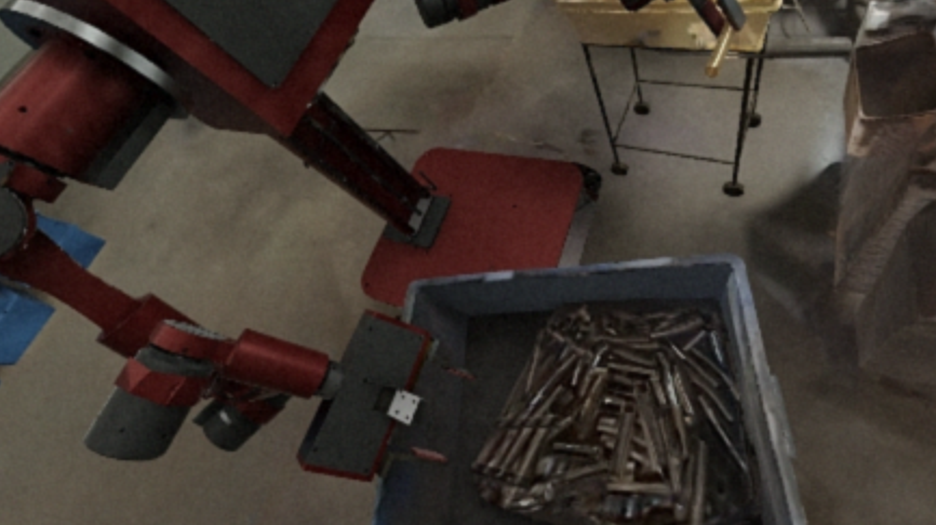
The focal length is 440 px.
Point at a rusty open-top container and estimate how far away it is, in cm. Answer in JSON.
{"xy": [915, 78], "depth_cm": 79.9}
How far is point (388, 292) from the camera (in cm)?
129.1
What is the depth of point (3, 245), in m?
0.396
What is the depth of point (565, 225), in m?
1.207
